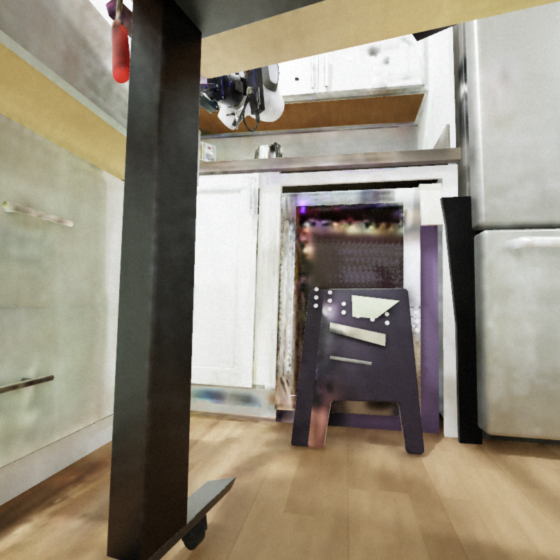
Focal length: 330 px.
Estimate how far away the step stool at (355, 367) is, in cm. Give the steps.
Real size ≈ 33.9 cm
Opposite edges: (300, 363), (416, 372)
Size in pixels = sqrt((416 - 300)^2 + (372 - 363)^2) = 116 px
Distance from the camera = focal length * real size / size in pixels = 330 * 33.9 / 116 = 96.4 cm
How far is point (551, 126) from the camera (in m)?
0.953
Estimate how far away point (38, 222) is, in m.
0.625
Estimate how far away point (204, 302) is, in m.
1.158
